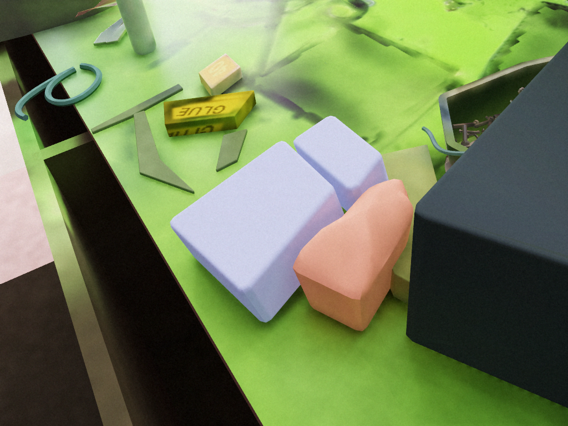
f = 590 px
true distance the surface at (9, 38) to the surface at (218, 118) (metres)	0.389
the glue bottle @ (140, 30) z distance from camera (metres)	0.716
true distance the glue bottle @ (140, 30) to the surface at (260, 229) (metres)	0.393
